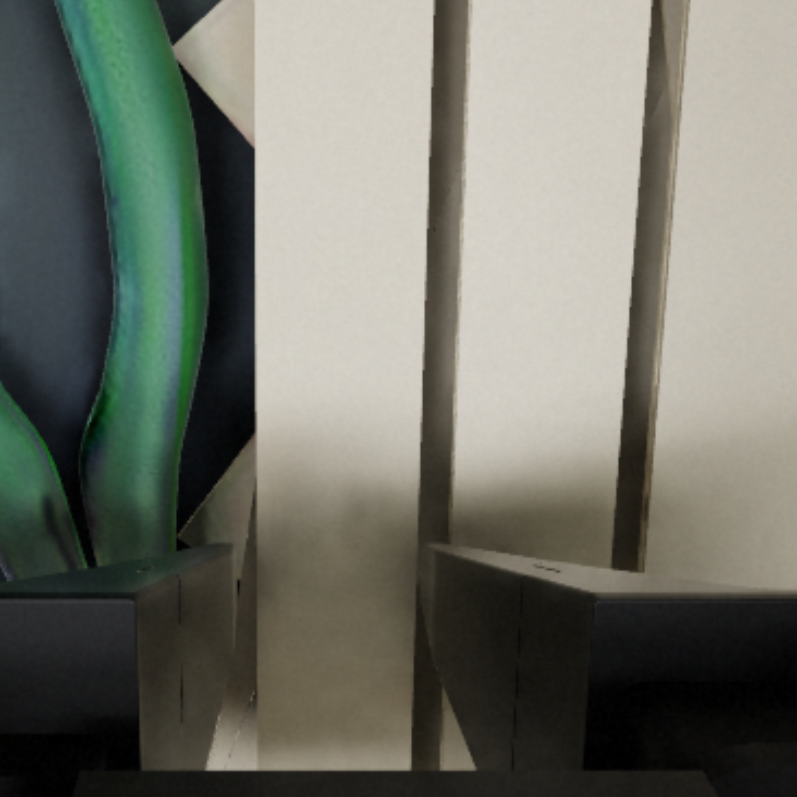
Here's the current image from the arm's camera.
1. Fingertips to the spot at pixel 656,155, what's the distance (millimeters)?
I'd put it at 87 millimeters.
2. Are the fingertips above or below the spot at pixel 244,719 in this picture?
The fingertips appear above the spot at pixel 244,719 in the picture.
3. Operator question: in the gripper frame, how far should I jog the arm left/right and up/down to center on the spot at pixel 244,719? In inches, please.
Shift 0.6 inches left and 1.3 inches down.
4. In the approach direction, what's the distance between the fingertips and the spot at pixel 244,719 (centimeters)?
Close to 0.8 centimeters.
